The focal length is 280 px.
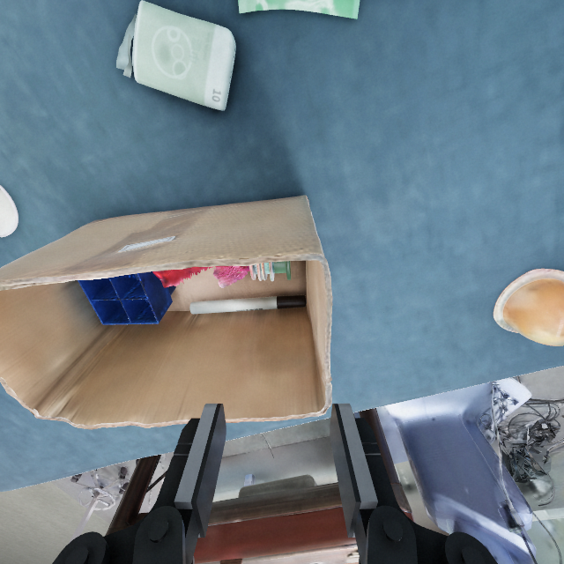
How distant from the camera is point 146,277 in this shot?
27.1 centimetres

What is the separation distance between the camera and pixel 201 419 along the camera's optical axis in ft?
0.350

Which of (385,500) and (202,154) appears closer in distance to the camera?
(385,500)

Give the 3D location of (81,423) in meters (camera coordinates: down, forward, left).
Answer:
(0.115, 0.225, 0.163)

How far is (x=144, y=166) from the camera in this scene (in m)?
0.280

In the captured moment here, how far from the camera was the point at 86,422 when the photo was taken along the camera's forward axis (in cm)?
22.6

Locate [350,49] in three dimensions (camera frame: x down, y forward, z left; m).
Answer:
(-0.194, 0.232, -0.057)

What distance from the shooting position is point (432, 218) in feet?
0.970

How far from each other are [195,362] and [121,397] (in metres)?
0.066

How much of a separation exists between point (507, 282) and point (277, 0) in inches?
14.41

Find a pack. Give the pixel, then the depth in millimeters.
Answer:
(173, 37), 215 millimeters

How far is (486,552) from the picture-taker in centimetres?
7.1

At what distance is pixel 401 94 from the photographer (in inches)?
9.67

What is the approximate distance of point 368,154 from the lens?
26.9 centimetres

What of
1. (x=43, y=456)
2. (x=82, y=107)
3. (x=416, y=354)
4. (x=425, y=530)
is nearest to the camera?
(x=425, y=530)

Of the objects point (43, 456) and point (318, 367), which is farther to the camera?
point (43, 456)

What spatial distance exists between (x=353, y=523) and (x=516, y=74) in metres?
0.343

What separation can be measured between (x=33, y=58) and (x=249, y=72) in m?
0.188
